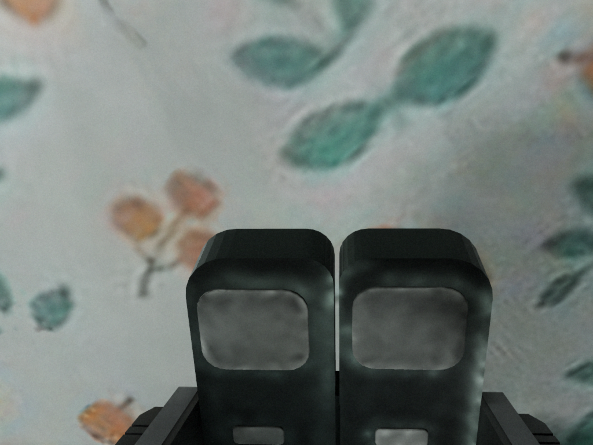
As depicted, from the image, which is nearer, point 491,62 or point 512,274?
point 491,62

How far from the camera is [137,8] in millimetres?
195

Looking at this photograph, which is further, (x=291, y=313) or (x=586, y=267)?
(x=586, y=267)

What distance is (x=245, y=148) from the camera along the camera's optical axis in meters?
0.21

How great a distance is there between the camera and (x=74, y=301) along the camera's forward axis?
244 mm

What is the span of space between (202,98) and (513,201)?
0.11 m

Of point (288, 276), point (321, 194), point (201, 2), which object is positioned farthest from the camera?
point (321, 194)

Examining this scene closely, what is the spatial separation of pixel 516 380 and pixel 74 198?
184 millimetres

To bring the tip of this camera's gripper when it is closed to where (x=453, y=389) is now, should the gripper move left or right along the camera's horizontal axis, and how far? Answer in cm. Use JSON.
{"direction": "right", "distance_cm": 2.3}

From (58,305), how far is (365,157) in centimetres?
13.2

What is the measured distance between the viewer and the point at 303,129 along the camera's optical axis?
21.0cm

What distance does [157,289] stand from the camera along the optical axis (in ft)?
0.79

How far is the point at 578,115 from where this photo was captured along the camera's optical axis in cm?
20.4

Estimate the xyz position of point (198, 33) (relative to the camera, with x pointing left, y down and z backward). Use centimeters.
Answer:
(3.1, -6.0, -19.8)

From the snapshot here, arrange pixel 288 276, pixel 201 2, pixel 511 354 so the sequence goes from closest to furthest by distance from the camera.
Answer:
pixel 288 276 < pixel 201 2 < pixel 511 354

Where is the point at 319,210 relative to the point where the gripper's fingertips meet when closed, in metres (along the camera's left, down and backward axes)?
(0.002, -0.053, -0.076)

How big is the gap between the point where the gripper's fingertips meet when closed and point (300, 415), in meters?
0.01

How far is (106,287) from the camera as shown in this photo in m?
0.24

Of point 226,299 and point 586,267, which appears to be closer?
point 226,299

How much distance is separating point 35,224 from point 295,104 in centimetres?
10.6

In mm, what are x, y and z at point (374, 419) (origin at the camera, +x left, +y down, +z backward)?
(-17, 43, -137)

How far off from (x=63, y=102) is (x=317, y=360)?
133 mm

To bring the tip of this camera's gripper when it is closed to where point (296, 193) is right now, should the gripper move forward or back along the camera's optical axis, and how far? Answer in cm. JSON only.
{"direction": "forward", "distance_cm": 7.3}

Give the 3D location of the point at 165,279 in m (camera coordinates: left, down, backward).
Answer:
(0.049, 0.022, -0.237)

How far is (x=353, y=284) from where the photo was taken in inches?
4.85

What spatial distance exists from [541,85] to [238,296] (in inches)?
5.13

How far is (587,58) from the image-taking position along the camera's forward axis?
196 millimetres
